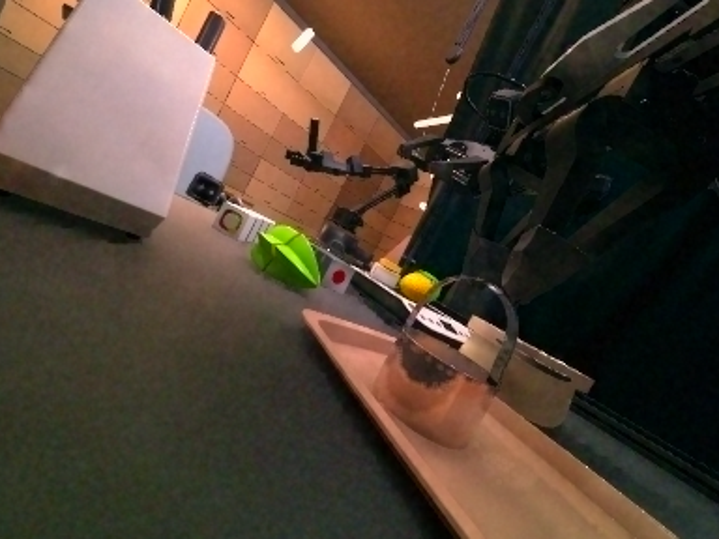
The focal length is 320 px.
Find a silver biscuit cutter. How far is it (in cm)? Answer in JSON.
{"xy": [427, 399], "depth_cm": 13.7}
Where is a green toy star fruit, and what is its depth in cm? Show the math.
Location: (264, 246)
Edge pixels: (252, 261), (285, 226)
Apparent size = √((285 − 252)² + (261 − 226)²) = 48 px
Physical size ≈ 4.6 cm
Depth = focal length × physical size / apparent size = 320 × 4.6 / 48 = 30.7 cm
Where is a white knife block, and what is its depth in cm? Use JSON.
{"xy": [117, 68], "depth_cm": 18.2}
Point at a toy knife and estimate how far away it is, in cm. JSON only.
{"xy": [214, 27], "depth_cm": 24.5}
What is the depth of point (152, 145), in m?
0.19
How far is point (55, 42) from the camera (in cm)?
16.3
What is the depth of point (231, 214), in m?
0.38
